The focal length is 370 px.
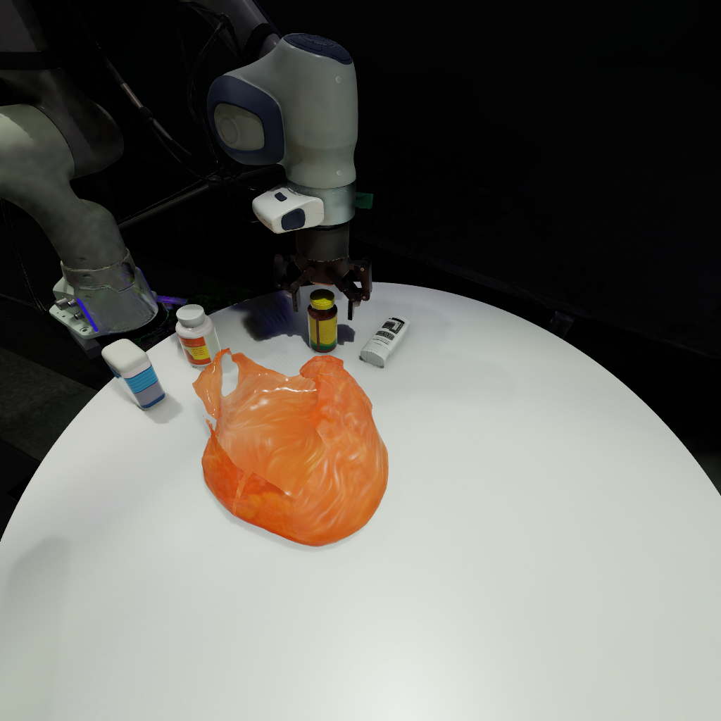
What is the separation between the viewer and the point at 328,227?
19.03 inches

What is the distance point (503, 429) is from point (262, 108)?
1.698ft

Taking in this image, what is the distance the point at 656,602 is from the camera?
0.40 meters

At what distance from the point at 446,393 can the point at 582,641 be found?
336 millimetres

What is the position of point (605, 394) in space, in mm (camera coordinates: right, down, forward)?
(412, 57, 621)

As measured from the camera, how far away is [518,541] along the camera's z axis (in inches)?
17.38

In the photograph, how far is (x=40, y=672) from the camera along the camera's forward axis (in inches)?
13.24

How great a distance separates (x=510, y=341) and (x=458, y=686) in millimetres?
534

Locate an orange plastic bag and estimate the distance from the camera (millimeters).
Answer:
[320,488], 402 millimeters

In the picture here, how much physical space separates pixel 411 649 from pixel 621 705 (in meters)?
0.20

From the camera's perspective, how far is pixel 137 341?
80.0 centimetres

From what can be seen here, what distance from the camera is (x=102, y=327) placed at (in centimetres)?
75.5

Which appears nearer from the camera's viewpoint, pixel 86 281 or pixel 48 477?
pixel 48 477

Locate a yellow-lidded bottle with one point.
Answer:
(319,320)

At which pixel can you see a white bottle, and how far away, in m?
(199, 355), 0.594 m

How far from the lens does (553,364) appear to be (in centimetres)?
66.8

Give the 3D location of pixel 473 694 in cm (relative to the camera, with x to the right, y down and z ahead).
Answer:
(10.4, 30.8, 34.1)

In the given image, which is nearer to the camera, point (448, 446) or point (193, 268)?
point (448, 446)

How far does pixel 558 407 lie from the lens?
59.6 centimetres

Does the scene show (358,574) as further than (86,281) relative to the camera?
No
